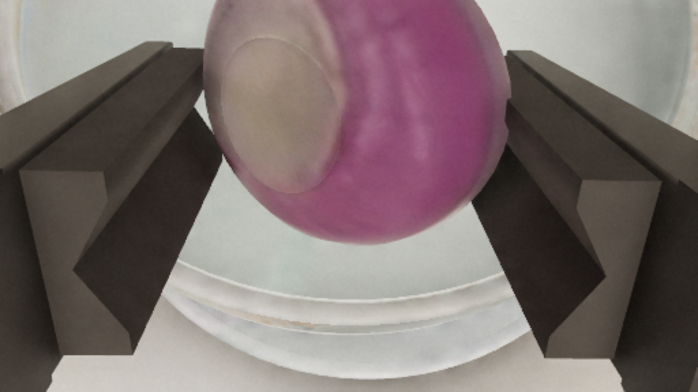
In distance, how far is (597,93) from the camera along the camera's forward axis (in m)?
0.08

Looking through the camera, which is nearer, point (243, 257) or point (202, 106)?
point (243, 257)

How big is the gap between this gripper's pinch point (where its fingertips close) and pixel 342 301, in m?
0.04

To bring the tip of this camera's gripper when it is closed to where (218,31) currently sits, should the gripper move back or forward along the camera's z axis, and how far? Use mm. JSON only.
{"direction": "back", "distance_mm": 23}

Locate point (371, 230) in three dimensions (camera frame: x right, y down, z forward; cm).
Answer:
(0.3, 0.5, 9.0)

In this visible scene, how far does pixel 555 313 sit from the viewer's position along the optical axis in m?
0.06

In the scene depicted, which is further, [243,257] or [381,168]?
[243,257]

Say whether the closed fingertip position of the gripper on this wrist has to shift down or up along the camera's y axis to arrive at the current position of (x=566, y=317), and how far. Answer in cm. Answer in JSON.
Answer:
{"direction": "down", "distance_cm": 2.9}

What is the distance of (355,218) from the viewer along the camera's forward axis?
0.09m

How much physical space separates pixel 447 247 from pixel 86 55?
5.19 inches

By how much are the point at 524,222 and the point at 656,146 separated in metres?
0.02

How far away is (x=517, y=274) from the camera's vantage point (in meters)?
0.07

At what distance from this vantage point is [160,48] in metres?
0.10

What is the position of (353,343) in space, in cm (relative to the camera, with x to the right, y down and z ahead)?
(0.2, 4.8, 19.3)

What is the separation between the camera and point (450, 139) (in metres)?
0.08

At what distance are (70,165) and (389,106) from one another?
38 millimetres

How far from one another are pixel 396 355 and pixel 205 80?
0.12 meters

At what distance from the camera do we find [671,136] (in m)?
0.07

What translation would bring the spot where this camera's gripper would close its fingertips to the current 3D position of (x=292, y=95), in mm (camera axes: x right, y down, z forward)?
(-6, 3, -29)

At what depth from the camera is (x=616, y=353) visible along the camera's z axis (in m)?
0.06

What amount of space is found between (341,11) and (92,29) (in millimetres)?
151

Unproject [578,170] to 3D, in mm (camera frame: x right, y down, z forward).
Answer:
(22, -2, 57)

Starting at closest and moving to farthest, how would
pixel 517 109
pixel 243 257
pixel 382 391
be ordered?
pixel 517 109, pixel 243 257, pixel 382 391

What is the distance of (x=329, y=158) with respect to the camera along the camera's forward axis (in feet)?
0.27

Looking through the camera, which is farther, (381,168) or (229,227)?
(229,227)

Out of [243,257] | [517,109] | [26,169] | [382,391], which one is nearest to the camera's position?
[26,169]
